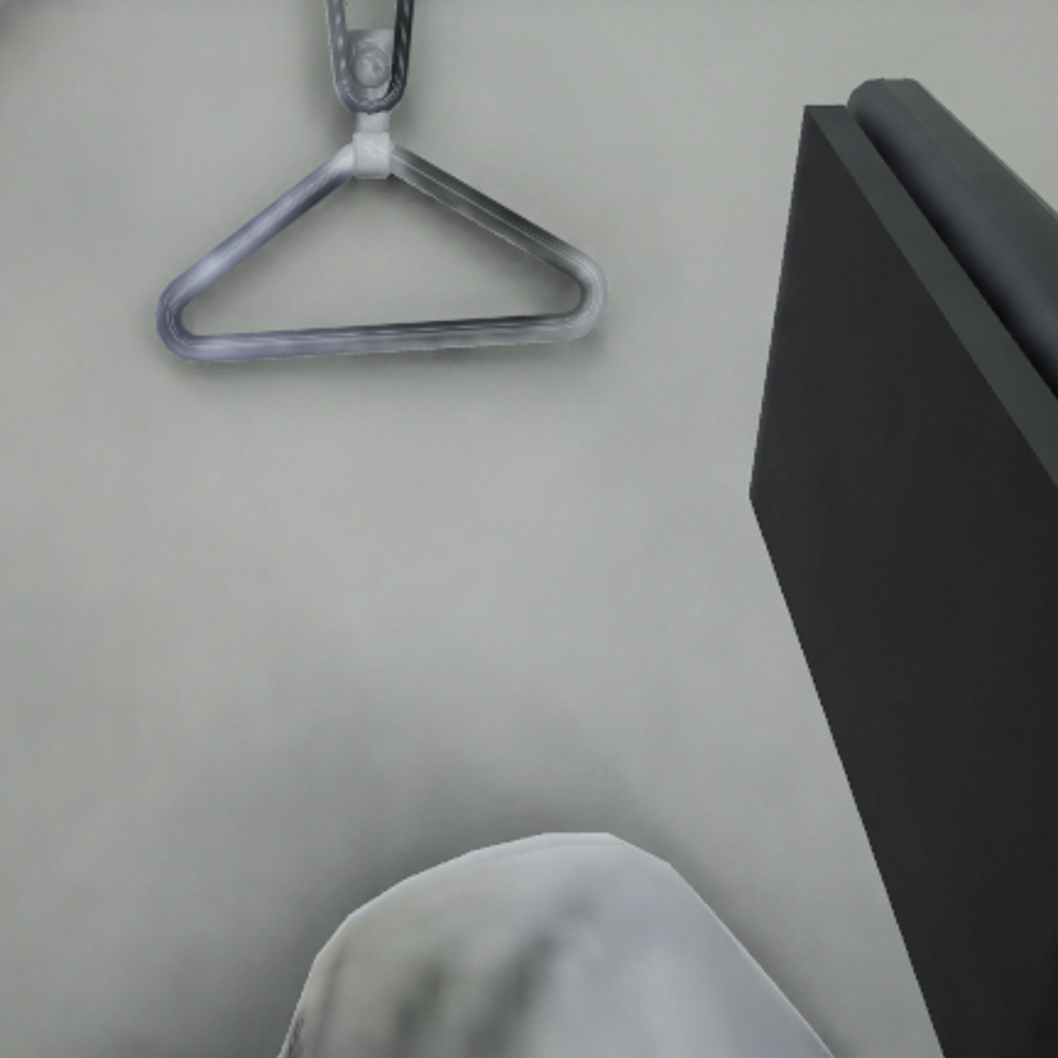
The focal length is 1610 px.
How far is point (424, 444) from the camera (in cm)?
17.9
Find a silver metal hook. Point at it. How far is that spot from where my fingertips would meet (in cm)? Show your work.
Where the fingertips would meet: pixel (352, 307), depth ≈ 9.2 cm
Silver metal hook: pixel (358, 84), depth ≈ 16.8 cm
Forward = object depth − fingertip depth = 16.8 − 9.2 = 7.6 cm
Right of the fingertips ≈ 0.2 cm
Down from the fingertips ≈ -3.4 cm
Distance = √(forward² + right² + down²) = √(7.6² + 0.2² + (-3.4)²) = 8.3 cm
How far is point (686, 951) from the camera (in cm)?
14.4
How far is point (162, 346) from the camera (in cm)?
17.7
